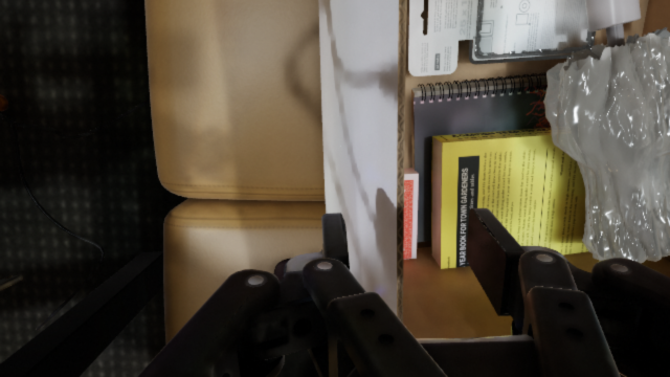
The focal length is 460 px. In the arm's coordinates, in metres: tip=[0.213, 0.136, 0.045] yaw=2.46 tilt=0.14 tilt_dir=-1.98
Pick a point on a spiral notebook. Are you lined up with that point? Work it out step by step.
Spiral notebook: pixel (430, 118)
Going straight down, the gripper lands at: (399, 223)
Error right in the image: about 0.060 m
Error up in the image: about 0.026 m
Image right, in the arm's axes = (cos(yaw), sin(yaw)) = (cos(2.46), sin(2.46)) = (-0.777, 0.630)
Image up, in the arm's axes = (-sin(yaw), cos(yaw)) = (-0.630, -0.777)
Move = error right * image right + error up * image up = 0.060 * (-0.777, 0.630) + 0.026 * (-0.630, -0.777) = (-0.063, 0.018) m
New position = tip + move = (0.213, 0.136) + (-0.063, 0.018) = (0.150, 0.154) m
Distance to move = sqrt((-0.063)^2 + 0.018^2) = 0.066 m
Lined up (within 0.02 m)? 0.066 >= 0.02, so no
